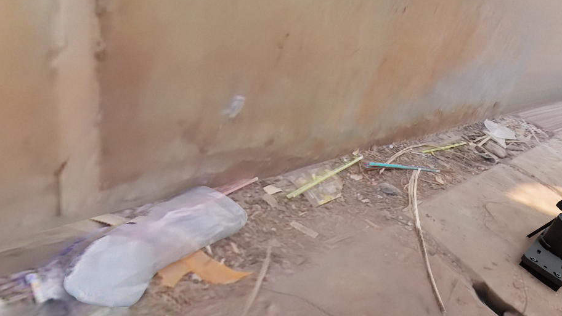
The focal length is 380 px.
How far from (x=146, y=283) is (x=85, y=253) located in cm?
7.2

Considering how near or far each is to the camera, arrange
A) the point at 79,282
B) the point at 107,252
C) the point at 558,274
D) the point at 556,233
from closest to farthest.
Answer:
the point at 79,282
the point at 107,252
the point at 558,274
the point at 556,233

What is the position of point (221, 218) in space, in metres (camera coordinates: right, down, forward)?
(-0.080, 0.083, 0.513)

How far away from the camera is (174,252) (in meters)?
0.447

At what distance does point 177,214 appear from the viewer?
48.9 centimetres

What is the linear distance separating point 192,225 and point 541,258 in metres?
0.576

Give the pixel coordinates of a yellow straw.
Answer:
(293, 196)

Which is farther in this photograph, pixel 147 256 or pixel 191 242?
pixel 191 242

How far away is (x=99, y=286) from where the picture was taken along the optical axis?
38.4 cm

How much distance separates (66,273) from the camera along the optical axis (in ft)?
1.280

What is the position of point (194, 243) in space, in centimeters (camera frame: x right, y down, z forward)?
(-10.6, 10.6, 46.9)

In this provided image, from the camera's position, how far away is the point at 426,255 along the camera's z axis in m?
0.576

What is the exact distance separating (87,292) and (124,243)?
0.211 ft

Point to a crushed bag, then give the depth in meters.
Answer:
(211, 213), 0.511 meters

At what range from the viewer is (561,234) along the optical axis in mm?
630

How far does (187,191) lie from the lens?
0.543 meters

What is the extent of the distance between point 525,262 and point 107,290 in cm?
62.8

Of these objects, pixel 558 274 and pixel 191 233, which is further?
pixel 558 274

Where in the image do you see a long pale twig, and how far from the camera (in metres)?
[429, 268], 0.552 metres

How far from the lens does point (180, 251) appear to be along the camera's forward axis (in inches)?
17.86
